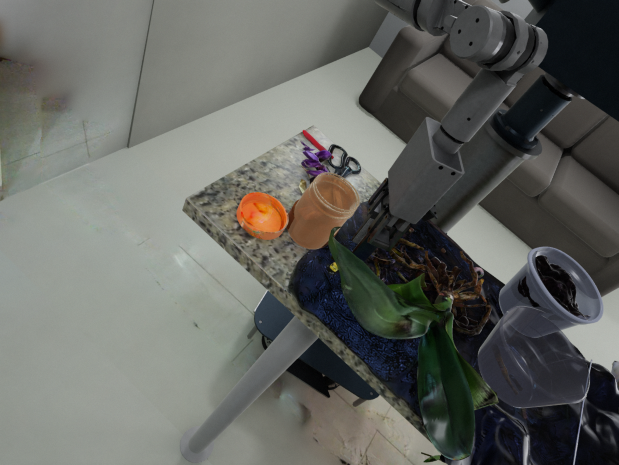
How far off is the purple orchid flowers seen at (x=317, y=157) from the spot at pixel (x=457, y=359) in cm? Answer: 41.0 centimetres
Report the depth value at the green orchid plant seen at (x=448, y=422). Give it in cm. Answer: 54.8 centimetres
Can you tell how far the purple orchid flowers seen at (x=317, y=157) is from the camera in cm? Answer: 80.1 centimetres
